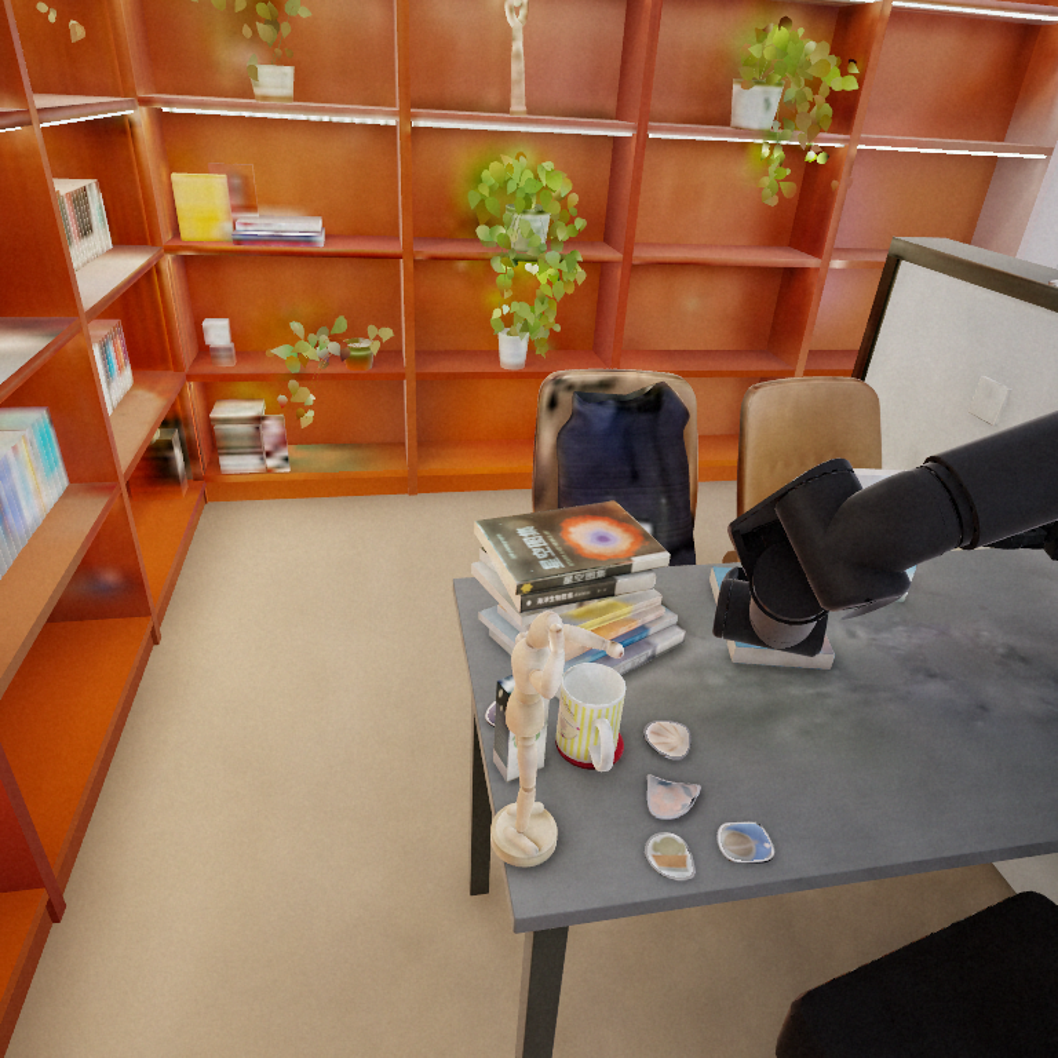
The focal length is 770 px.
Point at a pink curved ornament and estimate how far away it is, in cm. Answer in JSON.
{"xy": [672, 801], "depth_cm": 89.8}
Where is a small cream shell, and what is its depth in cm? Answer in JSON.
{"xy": [668, 737], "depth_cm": 98.8}
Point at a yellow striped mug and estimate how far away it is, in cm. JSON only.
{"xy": [583, 715], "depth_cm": 90.7}
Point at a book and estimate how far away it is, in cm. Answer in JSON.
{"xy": [569, 593], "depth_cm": 103.6}
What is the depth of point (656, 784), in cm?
91.7
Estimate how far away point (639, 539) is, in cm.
111.2
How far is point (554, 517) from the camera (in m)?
1.155
